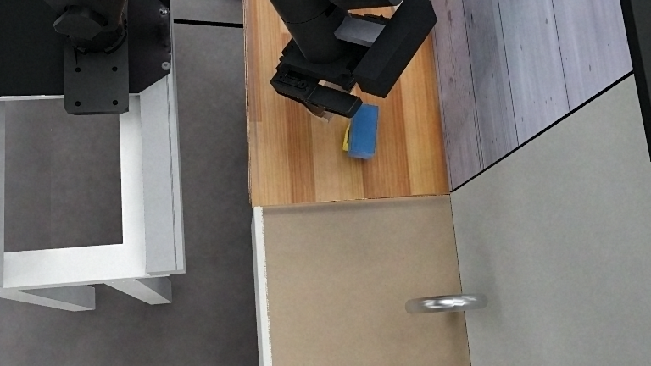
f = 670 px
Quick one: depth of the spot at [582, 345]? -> The camera is 52.5 cm from the spot at [582, 345].
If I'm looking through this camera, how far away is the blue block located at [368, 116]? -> Roughly 77.0 cm.
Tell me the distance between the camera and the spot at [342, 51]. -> 61.8 cm.
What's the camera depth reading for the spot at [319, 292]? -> It's about 77.3 cm away.
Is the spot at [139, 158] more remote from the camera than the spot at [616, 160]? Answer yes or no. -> yes
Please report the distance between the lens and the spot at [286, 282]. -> Approximately 77.0 cm.
